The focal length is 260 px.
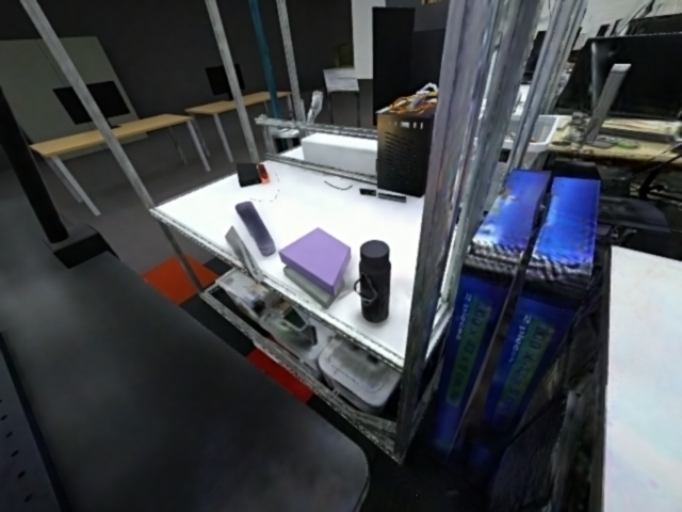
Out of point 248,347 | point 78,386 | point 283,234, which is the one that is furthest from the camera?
point 248,347

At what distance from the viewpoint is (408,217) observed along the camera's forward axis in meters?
1.142

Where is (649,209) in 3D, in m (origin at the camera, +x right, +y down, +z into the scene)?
(1.376, -0.207, 1.171)

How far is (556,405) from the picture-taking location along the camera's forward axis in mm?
758

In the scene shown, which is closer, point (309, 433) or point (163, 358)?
point (309, 433)

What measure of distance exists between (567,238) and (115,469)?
29.16 inches

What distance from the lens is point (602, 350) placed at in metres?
0.499

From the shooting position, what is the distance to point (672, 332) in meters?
0.499

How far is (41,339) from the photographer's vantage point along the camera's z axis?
34.0cm

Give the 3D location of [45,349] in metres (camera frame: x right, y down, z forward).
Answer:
(-0.368, 0.116, 0.327)

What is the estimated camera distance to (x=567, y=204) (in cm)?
60.8

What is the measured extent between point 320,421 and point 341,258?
0.609 meters

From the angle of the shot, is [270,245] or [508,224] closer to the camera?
[508,224]

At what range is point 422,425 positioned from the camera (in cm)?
117.6

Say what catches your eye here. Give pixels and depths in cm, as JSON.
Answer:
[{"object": "black flask", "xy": [377, 306], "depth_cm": 68.3}, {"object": "dark case", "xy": [250, 221], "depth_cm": 113.8}, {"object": "lilac box", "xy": [324, 257], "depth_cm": 84.0}, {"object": "blue carton", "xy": [469, 332], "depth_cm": 61.6}, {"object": "grey bar", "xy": [238, 248], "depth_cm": 100.3}]

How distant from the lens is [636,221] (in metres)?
1.114

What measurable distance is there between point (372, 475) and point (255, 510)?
1.122 meters

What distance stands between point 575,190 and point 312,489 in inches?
32.36
